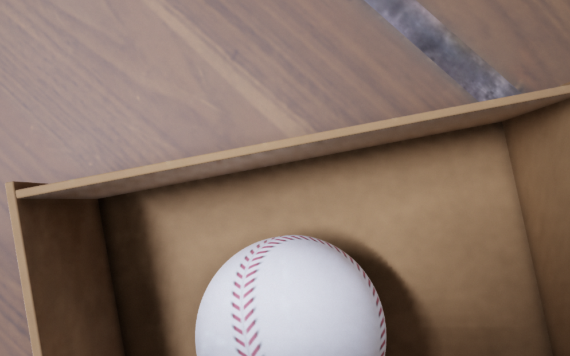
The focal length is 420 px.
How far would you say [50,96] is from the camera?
0.204 metres

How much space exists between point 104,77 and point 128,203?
0.208 ft

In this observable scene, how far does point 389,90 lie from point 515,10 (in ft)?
0.250

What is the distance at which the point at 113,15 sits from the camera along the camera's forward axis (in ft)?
0.679

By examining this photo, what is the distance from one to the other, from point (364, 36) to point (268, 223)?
0.341 feet

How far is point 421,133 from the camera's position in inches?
7.27

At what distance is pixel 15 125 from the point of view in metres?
0.203

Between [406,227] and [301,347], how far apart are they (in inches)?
3.78

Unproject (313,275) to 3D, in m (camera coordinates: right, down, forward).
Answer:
(0.009, 0.032, 0.139)

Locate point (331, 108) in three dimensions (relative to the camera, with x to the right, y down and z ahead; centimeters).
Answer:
(2.3, -3.4, 20.7)

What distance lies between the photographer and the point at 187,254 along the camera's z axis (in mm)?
199

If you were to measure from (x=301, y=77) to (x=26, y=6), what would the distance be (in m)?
0.140

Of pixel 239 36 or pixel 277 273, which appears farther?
pixel 239 36

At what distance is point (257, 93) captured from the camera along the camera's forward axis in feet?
0.677

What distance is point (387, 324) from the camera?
199 mm

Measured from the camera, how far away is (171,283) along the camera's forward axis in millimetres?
198

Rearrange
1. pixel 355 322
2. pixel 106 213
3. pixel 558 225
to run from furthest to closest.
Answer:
1. pixel 106 213
2. pixel 558 225
3. pixel 355 322

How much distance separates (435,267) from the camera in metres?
0.201

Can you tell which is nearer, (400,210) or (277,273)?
(277,273)

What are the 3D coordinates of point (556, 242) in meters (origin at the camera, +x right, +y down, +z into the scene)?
(0.117, 0.028, 0.181)

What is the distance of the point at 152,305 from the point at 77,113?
100 mm

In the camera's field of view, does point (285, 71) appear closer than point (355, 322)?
No

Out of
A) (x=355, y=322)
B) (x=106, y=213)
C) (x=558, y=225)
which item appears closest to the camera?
(x=355, y=322)
